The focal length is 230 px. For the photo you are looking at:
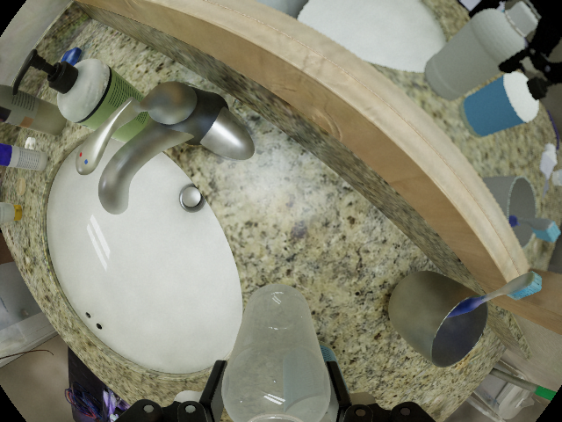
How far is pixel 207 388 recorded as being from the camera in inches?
3.22

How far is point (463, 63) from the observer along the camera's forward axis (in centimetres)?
5.4

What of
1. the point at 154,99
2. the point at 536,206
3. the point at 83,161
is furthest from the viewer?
the point at 154,99

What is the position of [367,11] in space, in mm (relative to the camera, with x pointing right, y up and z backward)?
(36, 83, -65)

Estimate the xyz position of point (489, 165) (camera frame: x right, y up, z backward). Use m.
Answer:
(0.111, 0.024, -0.083)

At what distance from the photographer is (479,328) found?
150 millimetres

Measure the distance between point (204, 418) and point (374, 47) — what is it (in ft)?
0.58

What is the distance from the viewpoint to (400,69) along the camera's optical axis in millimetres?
83

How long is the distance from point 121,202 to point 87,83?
12.1 centimetres

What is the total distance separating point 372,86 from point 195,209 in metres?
0.37

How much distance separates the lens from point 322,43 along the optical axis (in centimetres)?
10.2

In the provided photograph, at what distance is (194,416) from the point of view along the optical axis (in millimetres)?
60

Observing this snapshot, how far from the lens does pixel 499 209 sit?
9.9cm

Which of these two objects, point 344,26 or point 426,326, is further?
point 426,326

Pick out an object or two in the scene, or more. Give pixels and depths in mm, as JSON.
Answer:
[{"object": "tap handle", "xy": [170, 106], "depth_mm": 165}, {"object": "toothbrush", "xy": [526, 285], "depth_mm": 79}, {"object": "clear bottle", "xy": [270, 374], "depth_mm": 82}, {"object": "grey metal cup", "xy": [442, 340], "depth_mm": 186}]

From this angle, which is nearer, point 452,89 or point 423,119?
point 452,89

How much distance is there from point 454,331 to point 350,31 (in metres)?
0.30

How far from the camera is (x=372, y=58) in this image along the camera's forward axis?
8.9 cm
